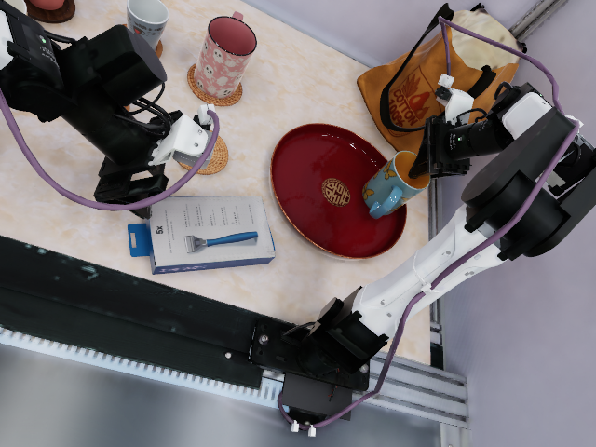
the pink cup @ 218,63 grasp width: 8.5 cm
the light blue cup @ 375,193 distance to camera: 85.4 cm
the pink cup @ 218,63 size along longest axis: 15.9 cm
